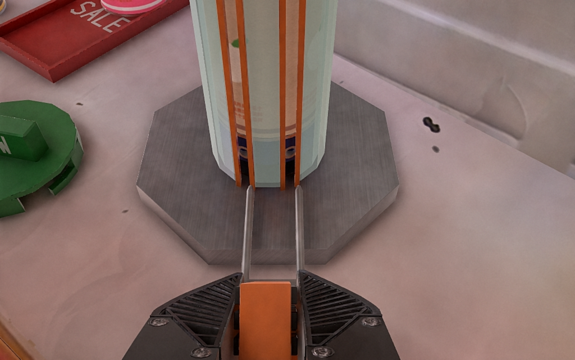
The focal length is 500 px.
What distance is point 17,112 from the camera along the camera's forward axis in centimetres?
33.3

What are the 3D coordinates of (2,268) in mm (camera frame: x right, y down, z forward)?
(-157, 48, 273)

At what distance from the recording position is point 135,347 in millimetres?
131

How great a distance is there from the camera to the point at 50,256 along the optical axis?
0.913 feet

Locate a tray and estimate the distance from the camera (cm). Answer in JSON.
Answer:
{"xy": [81, 31], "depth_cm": 41.9}

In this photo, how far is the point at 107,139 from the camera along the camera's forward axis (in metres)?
0.34

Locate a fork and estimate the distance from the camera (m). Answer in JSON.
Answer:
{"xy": [272, 336], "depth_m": 0.152}

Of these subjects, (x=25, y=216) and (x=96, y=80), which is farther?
(x=96, y=80)

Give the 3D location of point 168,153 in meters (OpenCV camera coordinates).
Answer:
(-0.074, -0.017, 0.309)

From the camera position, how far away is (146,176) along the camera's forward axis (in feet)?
0.97

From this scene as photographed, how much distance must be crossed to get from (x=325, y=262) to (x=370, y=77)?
175mm

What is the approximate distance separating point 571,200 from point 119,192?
0.921ft

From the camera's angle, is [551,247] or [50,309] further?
[551,247]

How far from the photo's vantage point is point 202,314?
0.506 ft

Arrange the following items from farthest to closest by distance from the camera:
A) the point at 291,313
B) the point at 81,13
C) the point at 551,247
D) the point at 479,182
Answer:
the point at 81,13, the point at 479,182, the point at 551,247, the point at 291,313

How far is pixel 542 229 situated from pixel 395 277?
97 mm

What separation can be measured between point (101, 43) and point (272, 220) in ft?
0.75

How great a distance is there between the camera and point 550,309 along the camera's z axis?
25.9cm

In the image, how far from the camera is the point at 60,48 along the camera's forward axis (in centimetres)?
40.4
